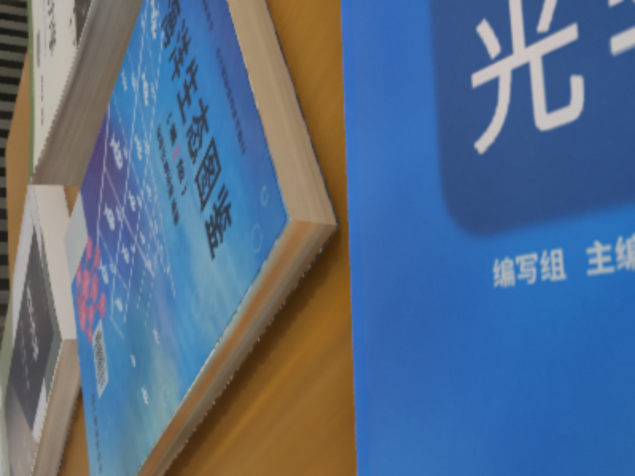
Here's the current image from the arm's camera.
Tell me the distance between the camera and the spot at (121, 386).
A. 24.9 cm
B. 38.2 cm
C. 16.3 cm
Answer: B
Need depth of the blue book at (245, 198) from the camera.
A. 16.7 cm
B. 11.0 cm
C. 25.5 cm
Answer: C
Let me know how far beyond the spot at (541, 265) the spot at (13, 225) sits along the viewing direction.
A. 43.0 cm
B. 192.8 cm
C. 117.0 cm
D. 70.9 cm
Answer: D
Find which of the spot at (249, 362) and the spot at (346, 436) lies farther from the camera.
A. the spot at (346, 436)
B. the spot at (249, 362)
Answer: B
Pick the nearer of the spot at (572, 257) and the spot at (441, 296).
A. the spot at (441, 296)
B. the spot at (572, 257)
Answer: B
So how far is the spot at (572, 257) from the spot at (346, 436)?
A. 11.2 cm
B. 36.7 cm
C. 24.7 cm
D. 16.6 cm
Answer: A
